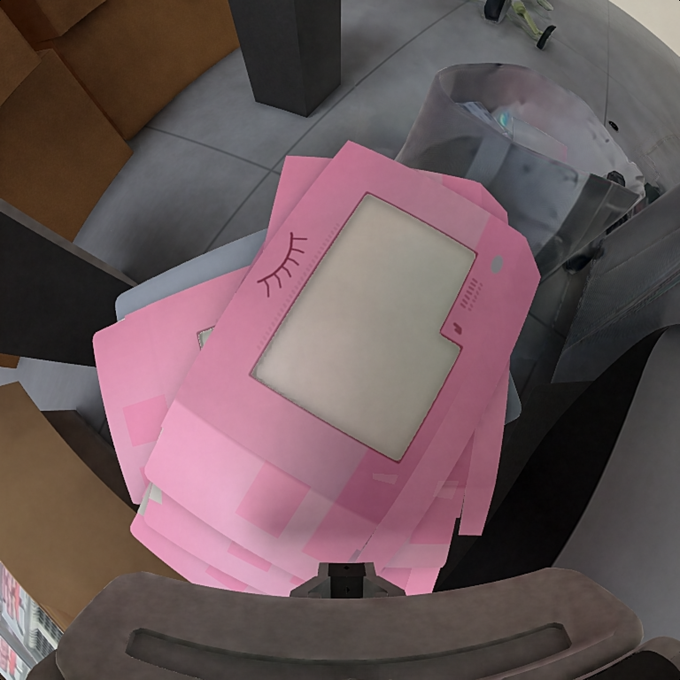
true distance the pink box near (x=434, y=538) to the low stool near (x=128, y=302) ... 311 millimetres.
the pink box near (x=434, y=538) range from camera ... 198 millimetres.
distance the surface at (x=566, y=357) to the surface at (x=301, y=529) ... 367 millimetres.
